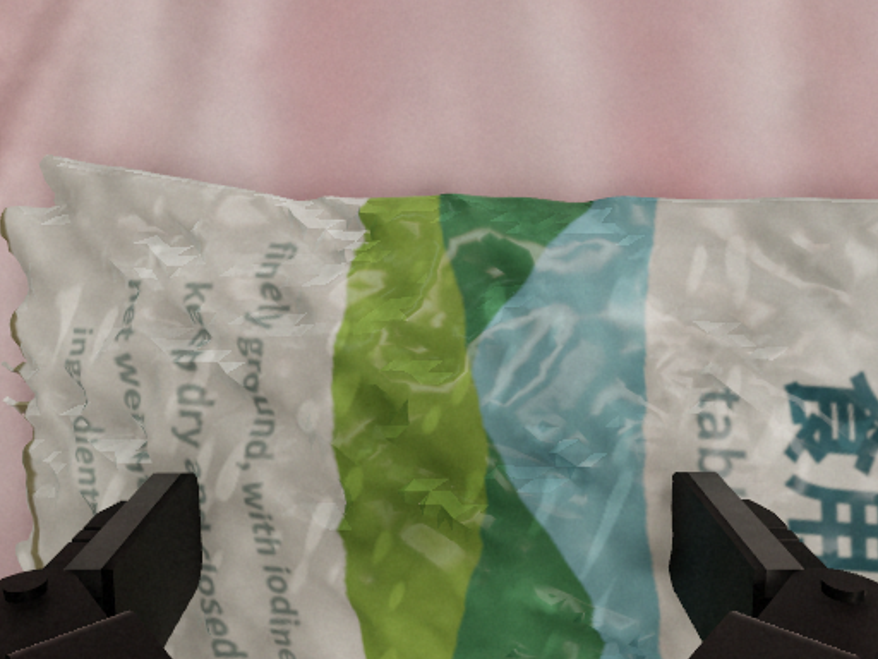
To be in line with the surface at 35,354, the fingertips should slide 79 mm left.
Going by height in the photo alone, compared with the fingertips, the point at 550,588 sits lower.
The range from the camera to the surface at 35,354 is 155 mm.
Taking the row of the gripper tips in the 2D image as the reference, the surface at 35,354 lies above it.
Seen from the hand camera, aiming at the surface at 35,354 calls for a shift up.
